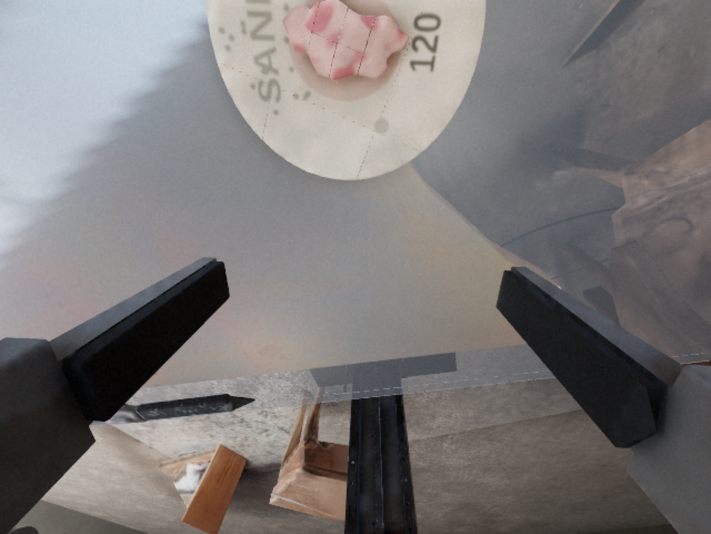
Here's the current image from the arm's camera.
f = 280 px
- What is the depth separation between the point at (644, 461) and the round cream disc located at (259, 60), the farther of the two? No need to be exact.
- 2 in
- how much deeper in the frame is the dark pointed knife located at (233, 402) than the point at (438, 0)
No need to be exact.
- 5 in
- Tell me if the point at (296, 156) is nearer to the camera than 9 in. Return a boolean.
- true
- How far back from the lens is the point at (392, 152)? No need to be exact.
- 5 in
